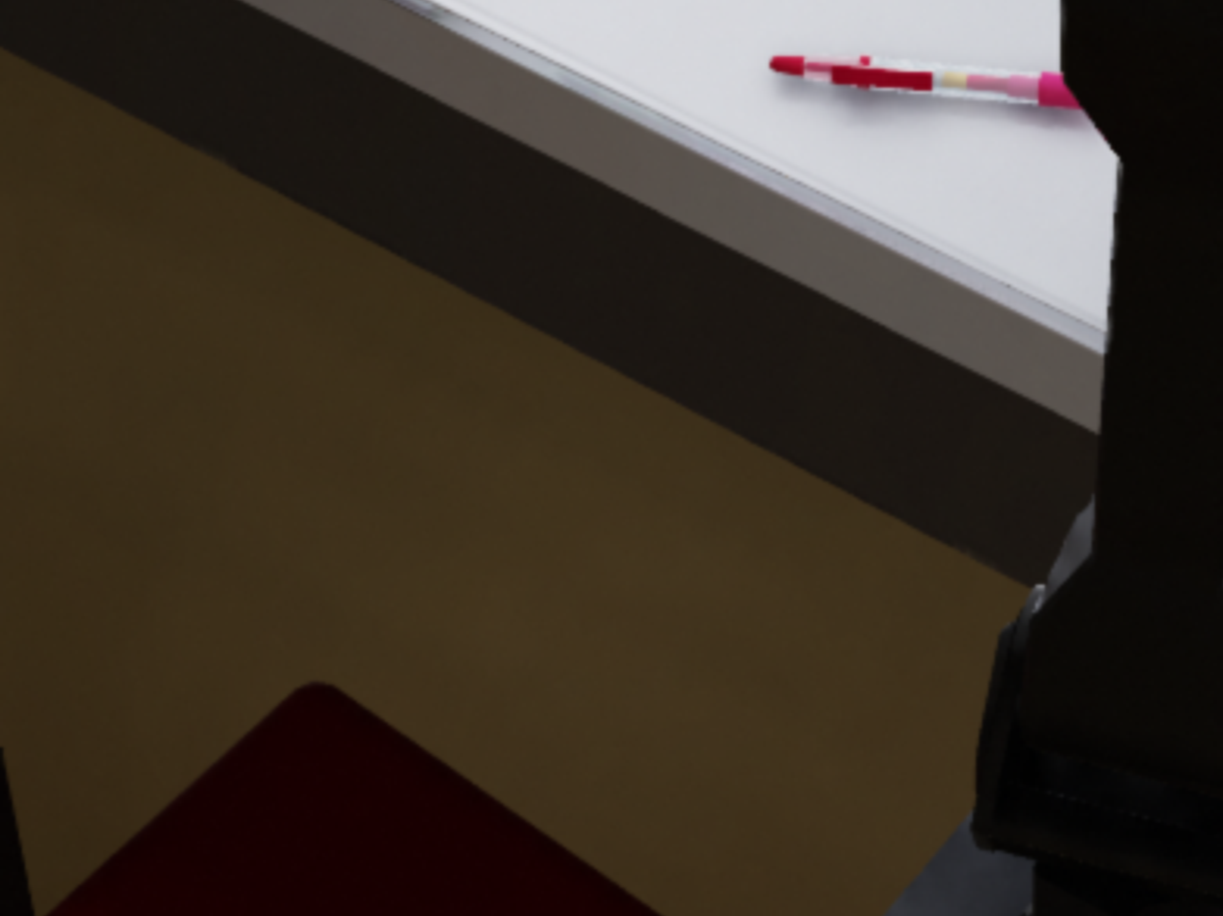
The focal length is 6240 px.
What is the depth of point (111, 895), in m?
2.262
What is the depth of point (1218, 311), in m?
1.646
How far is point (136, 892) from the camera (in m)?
2.264
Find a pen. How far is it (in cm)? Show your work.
Location: (842, 67)
Edges: (770, 61), (1038, 90)
Span in the image = √((1038 − 770)² + (90 − 61)²) = 270 px
Actual span ≈ 9.0 cm
Depth = focal length × actual span / span in the image = 6240 × 9.0 / 270 = 208.0 cm
